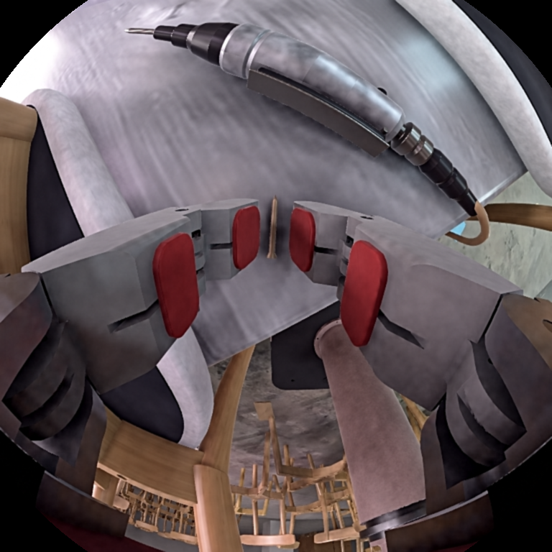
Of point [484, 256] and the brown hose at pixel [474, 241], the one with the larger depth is point [484, 256].
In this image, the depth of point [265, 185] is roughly 15.1cm.
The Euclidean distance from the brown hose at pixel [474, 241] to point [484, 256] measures 118.0cm.
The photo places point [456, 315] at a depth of 3.8cm.
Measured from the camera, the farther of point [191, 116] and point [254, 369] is point [254, 369].
